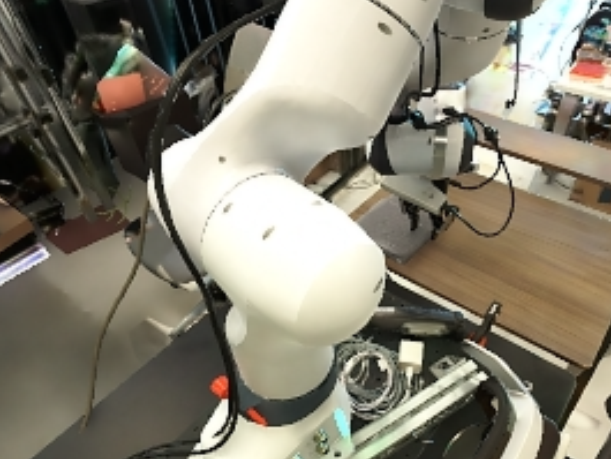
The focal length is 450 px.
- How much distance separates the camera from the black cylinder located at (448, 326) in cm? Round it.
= 72
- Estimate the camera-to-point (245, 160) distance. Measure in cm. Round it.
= 38
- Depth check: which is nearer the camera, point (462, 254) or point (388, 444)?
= point (388, 444)
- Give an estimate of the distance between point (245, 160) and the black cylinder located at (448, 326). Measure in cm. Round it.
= 49
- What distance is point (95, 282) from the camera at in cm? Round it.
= 212
